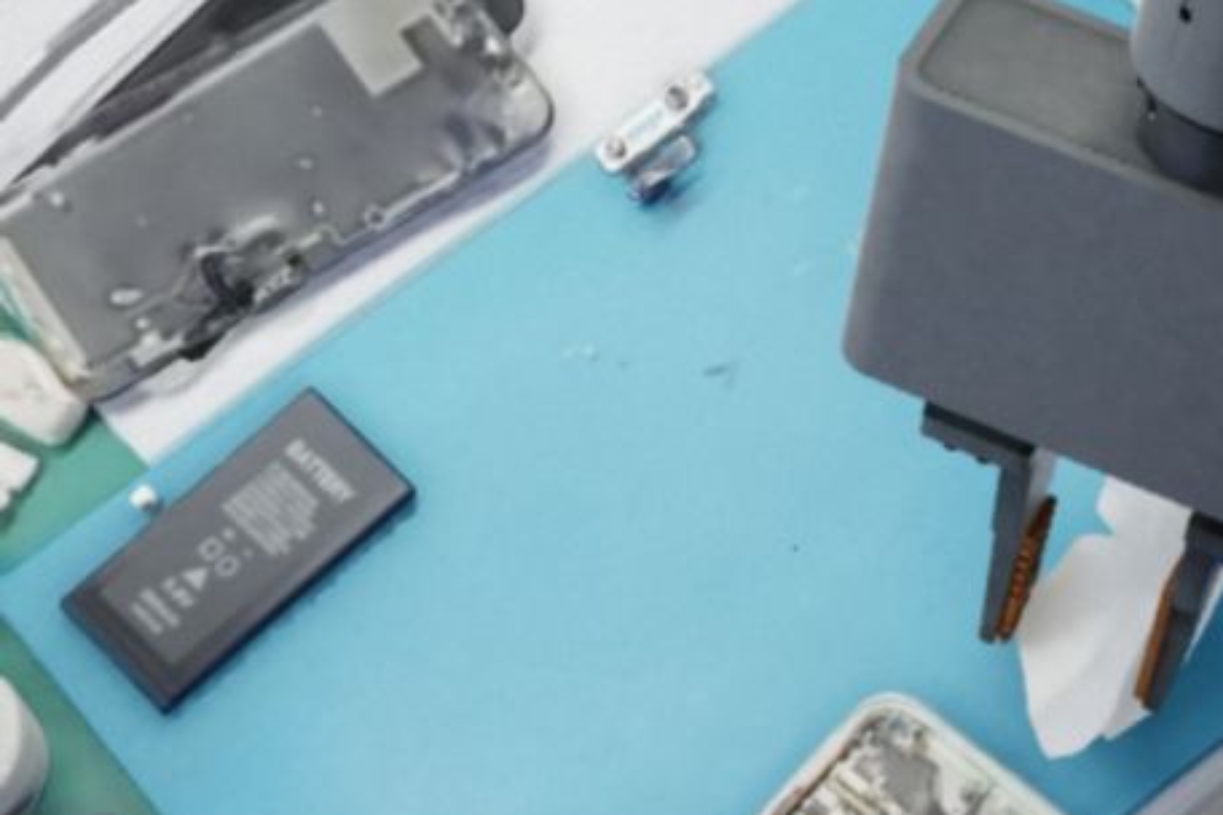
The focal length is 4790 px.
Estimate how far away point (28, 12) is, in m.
1.266
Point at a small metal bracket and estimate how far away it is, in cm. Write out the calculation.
Location: (623, 154)
Opposite edges: (601, 167), (708, 83)
Apparent size = √((708 − 601)² + (167 − 83)²) = 136 px
True size ≈ 3.6 cm
Depth = focal length × true size ÷ apparent size = 4790 × 3.6 ÷ 136 = 126.8 cm
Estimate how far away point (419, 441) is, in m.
1.202
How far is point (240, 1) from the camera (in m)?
1.257
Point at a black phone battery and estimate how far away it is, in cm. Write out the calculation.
Location: (138, 601)
Opposite edges: (110, 660), (364, 439)
Apparent size = √((364 − 110)² + (660 − 439)²) = 337 px
True size ≈ 8.4 cm
Depth = focal length × true size ÷ apparent size = 4790 × 8.4 ÷ 337 = 119.4 cm
